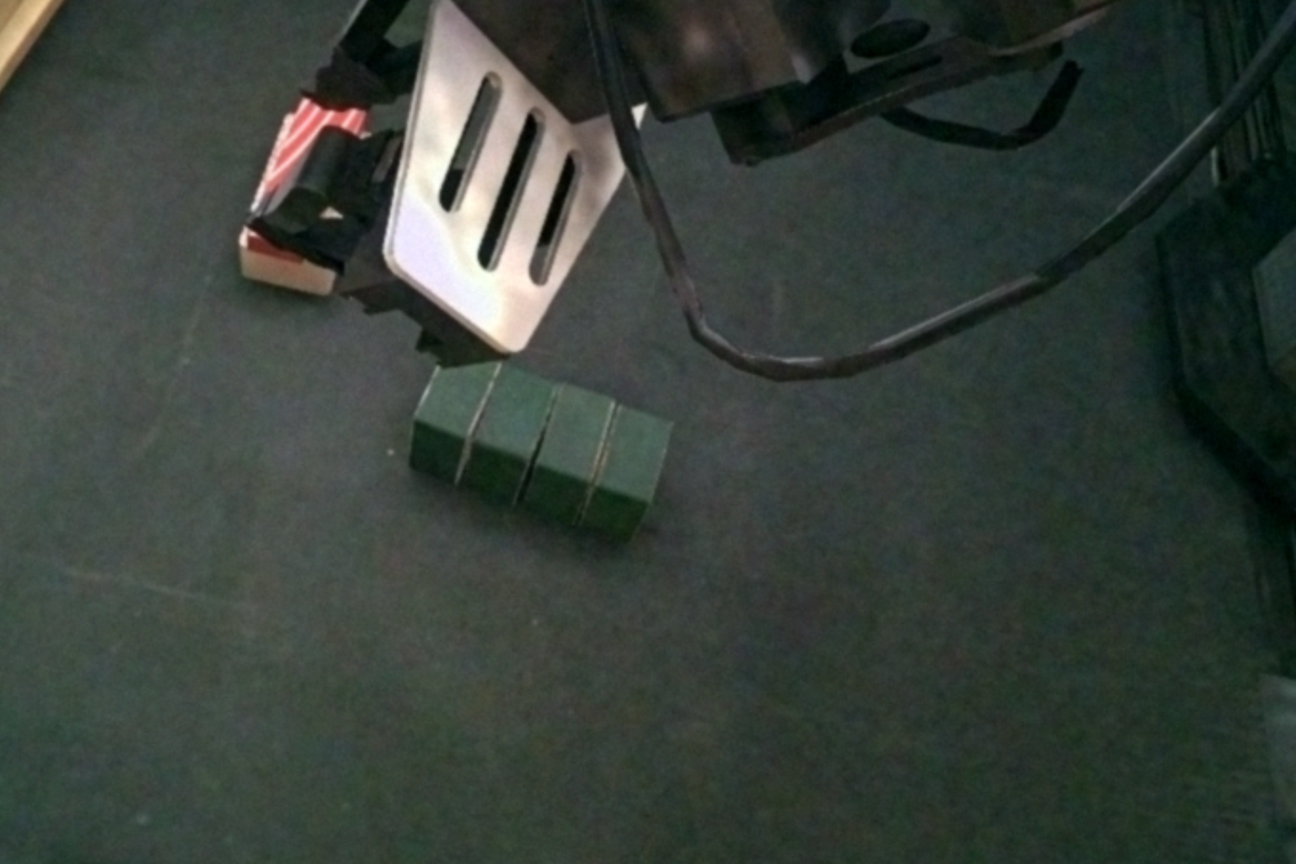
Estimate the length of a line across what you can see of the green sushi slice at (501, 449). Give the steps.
True size ~ 5.0 cm
Edges: (484, 494), (532, 372)
Size in the image = sqrt((532 - 484)**2 + (494 - 372)**2) = 131 px
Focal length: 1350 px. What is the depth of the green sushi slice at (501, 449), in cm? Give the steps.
Depth = focal length * true size / size in the image = 1350 * 5.0 / 131 = 51.5 cm
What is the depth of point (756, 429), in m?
0.55
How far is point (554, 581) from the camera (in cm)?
49.9
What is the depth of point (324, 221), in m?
0.37
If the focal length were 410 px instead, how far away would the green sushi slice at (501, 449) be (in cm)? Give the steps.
Depth = focal length * true size / size in the image = 410 * 5.0 / 131 = 15.6 cm
